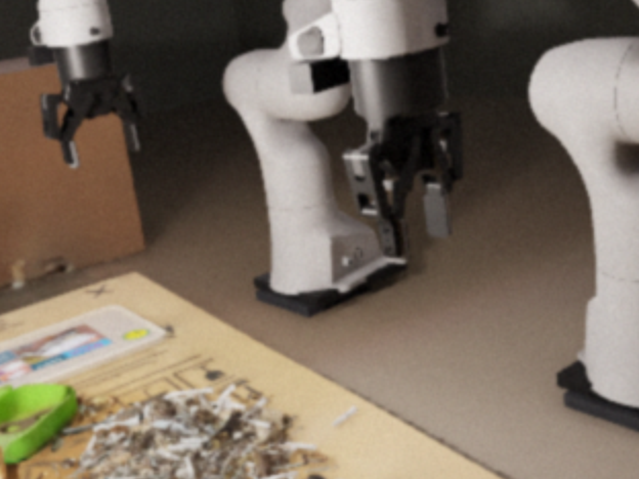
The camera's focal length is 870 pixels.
### Is it the case that the green case at column 7, row 402 is closer to the camera than the surface at column 101, row 138? Yes or no?
Yes

### Is it the case that the surface at column 306, row 297 is closer to the camera than the surface at column 363, row 35? Yes or no?
No

### Is it the case that the surface at column 338, row 230 is closer to the camera than the surface at column 238, row 416? Yes or no?
No

### How far back from the lens is the surface at column 17, row 375, in feet? Reply in plain English.
About 4.1 ft.

